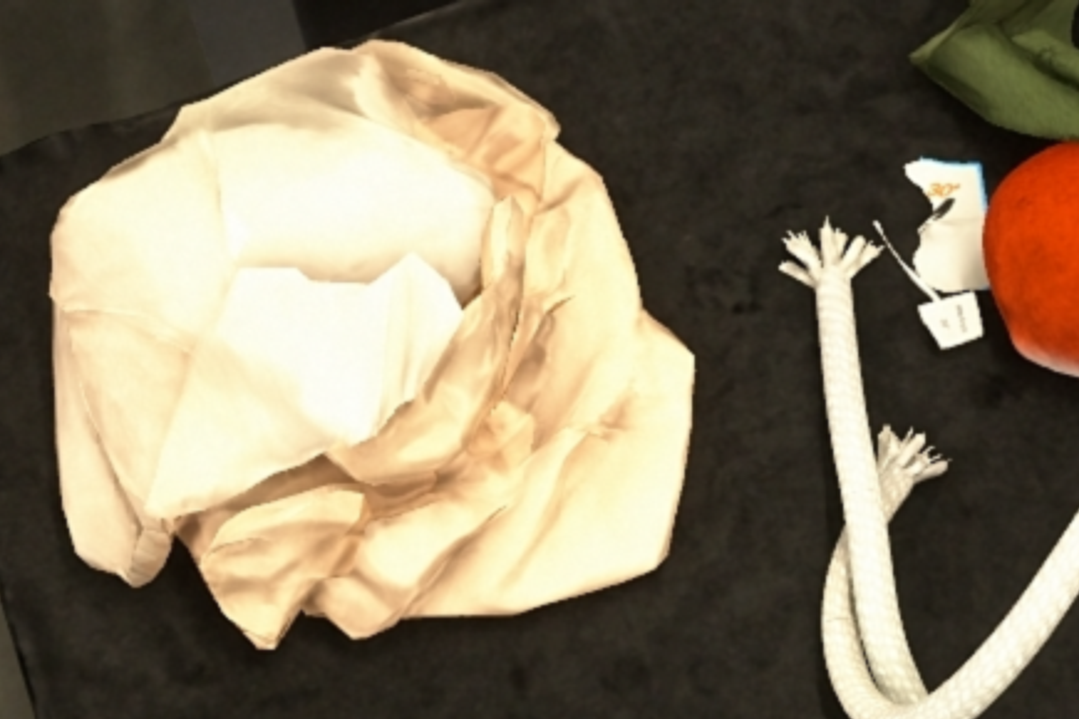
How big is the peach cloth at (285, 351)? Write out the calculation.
True size ≈ 19.4 cm
Endpoints: (54, 387), (639, 297)
Size in the image = √((639 − 54)² + (387 − 297)²) = 592 px
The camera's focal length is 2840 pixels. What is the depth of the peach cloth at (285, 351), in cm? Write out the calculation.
Distance from the camera = focal length × true size ÷ size in the image = 2840 × 19.4 ÷ 592 = 93.1 cm
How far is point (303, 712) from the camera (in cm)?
92.3
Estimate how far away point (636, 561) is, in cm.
92.1
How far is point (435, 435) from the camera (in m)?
0.873
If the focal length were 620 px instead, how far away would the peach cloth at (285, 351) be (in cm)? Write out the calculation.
Distance from the camera = focal length × true size ÷ size in the image = 620 × 19.4 ÷ 592 = 20.3 cm
